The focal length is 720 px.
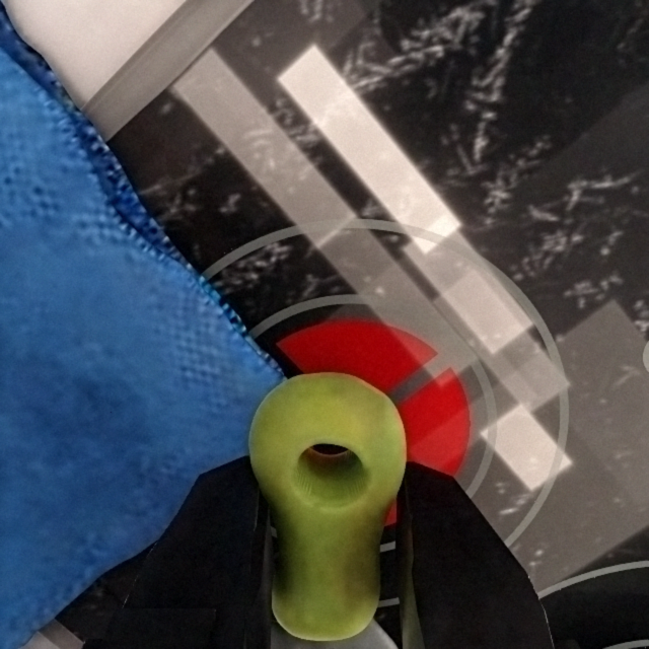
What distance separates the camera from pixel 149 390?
0.141 metres

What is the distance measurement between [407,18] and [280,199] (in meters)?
0.038

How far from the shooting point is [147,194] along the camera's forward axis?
13.4 cm

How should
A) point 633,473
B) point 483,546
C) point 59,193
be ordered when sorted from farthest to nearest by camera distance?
point 633,473
point 59,193
point 483,546

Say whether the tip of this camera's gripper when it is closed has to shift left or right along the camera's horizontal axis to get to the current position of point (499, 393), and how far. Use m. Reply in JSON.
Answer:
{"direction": "right", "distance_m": 0.035}

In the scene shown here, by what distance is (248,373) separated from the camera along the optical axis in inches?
5.52

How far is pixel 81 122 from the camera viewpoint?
0.416 feet

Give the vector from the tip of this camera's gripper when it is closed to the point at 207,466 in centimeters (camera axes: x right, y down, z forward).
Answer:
(-2.5, -0.4, 2.4)

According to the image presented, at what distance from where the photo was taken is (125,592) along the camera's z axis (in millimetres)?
166

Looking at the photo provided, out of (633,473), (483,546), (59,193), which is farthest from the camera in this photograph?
(633,473)

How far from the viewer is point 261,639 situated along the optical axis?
0.091 meters

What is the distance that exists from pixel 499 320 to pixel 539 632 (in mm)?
72

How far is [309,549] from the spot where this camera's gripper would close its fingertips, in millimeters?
15

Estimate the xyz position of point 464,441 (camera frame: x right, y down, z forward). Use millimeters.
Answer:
(30, 25, 152)

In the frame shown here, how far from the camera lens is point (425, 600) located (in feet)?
0.279

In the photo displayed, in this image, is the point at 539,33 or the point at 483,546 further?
the point at 539,33

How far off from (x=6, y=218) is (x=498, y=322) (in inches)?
3.67

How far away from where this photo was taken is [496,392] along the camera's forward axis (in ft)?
0.486

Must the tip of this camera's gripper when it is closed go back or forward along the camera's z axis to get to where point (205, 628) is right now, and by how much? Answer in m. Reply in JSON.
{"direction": "back", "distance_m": 0.042}

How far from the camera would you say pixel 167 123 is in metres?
0.130

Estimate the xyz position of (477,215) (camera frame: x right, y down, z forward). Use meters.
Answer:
(0.029, -0.020, 0.135)

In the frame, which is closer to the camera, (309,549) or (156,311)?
(309,549)

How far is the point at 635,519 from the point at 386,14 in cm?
11.7

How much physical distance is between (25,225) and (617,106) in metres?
0.106

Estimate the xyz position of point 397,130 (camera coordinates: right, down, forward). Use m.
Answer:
(0.013, -0.035, 0.130)

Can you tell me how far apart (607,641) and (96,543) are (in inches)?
4.73
